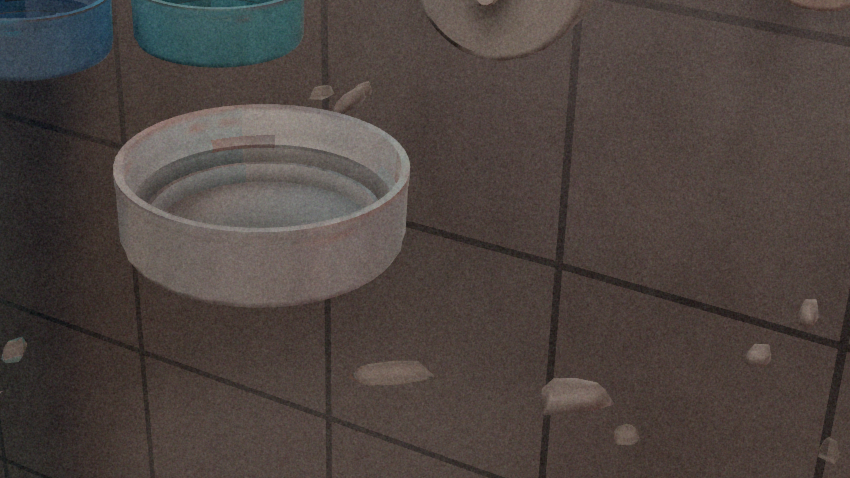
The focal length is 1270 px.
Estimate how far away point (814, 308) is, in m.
0.17
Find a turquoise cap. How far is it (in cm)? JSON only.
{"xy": [171, 6], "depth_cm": 22.9}
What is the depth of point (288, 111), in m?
0.19
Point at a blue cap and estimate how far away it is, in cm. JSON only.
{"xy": [43, 13], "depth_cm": 24.6}
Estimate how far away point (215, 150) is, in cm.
19.0
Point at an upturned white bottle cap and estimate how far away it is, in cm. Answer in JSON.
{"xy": [331, 186], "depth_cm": 19.0}
